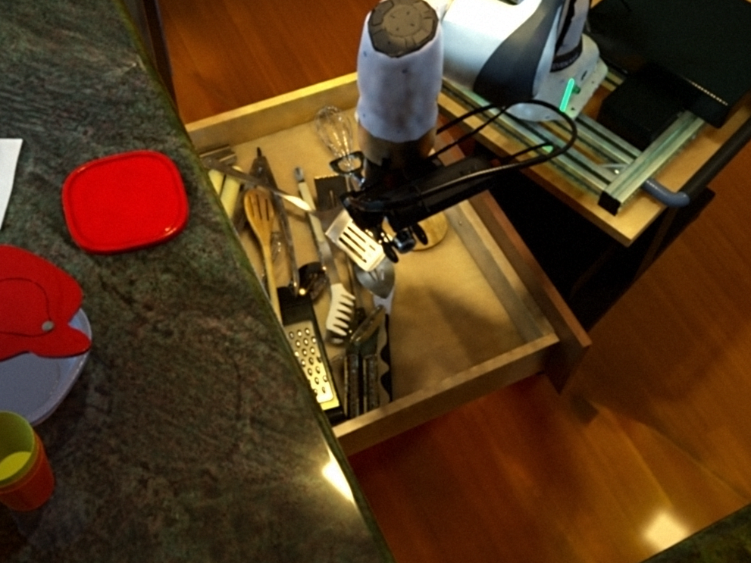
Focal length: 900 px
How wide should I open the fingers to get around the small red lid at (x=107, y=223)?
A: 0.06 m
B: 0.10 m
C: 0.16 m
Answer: C: 0.16 m
